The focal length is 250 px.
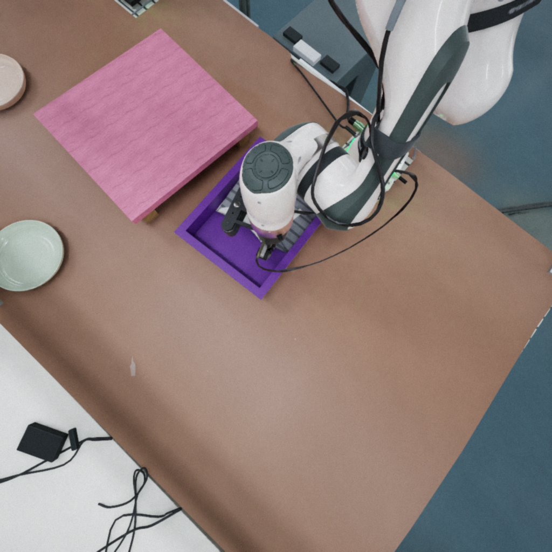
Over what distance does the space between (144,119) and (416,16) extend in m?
0.714

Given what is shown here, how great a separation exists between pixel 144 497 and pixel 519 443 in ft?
6.128

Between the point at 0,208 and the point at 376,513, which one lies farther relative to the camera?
the point at 0,208

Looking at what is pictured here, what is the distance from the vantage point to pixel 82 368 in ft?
2.114

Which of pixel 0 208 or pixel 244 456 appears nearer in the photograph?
pixel 244 456

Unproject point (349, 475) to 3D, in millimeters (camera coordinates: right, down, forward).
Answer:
(188, 509, 627)

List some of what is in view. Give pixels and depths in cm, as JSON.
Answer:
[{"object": "black cables", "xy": [108, 545], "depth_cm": 58.1}, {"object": "power adapter", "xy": [36, 441], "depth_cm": 59.9}, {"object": "green plate", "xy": [30, 265], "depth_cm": 67.9}, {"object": "pink board", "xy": [158, 129], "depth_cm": 67.9}]

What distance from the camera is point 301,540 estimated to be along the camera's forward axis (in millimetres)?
599

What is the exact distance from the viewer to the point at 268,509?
0.607 metres

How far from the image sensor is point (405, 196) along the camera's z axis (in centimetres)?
76.9

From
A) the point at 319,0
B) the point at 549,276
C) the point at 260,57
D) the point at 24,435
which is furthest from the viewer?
the point at 319,0

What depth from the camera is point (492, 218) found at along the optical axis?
769 millimetres

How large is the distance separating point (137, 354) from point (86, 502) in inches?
14.07

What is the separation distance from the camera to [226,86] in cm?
80.7

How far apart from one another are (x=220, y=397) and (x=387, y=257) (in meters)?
0.613

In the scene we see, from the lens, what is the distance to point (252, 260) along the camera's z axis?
0.709 metres

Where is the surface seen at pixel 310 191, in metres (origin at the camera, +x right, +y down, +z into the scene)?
(0.053, -0.130, 0.376)

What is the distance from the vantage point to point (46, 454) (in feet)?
1.954
